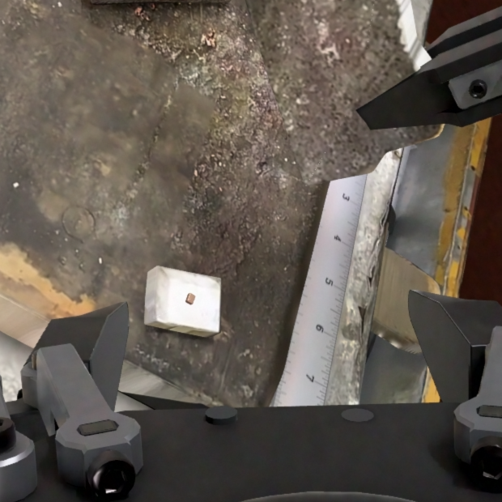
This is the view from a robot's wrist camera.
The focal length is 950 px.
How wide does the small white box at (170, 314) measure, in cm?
3.1cm
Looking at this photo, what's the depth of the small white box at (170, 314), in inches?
14.2in
